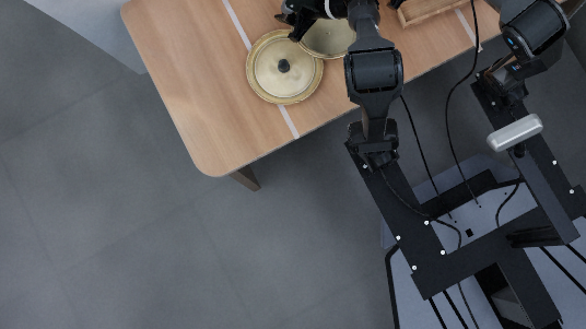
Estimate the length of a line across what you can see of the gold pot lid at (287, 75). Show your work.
Actual span ≈ 16.8 cm
Edge pixels: (254, 43), (308, 96)
Span in the image = √((308 - 254)² + (96 - 43)²) = 76 px
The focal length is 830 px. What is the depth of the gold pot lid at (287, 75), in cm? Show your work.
Distance = focal length · actual span / span in the image = 830 · 16.8 / 76 = 183.5 cm
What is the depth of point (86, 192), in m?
2.523
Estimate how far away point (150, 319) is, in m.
2.447
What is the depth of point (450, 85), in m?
2.543
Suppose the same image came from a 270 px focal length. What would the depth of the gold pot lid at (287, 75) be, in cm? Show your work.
Distance = focal length · actual span / span in the image = 270 · 16.8 / 76 = 59.7 cm
